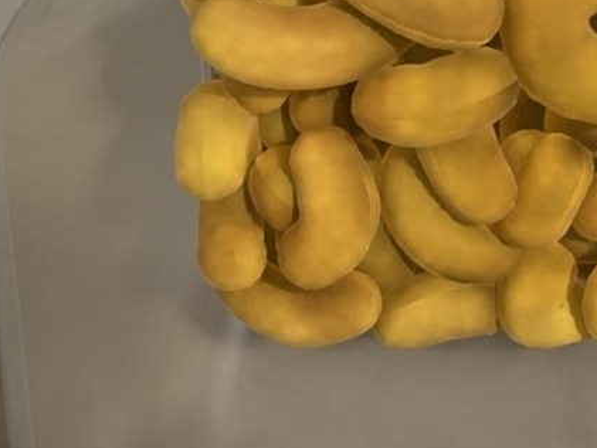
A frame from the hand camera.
estimated depth of the puff seen at <341, 168>: 25.0 centimeters
lens-to-spot at <512, 193> distance: 25.4 centimeters
the spot at <207, 183> z distance from camera: 24.3 centimeters
line length the spot at <207, 183> to the puff seen at <341, 168>: 2.5 centimeters
d(the spot at <271, 257>, the spot at <287, 177>): 3.3 centimeters
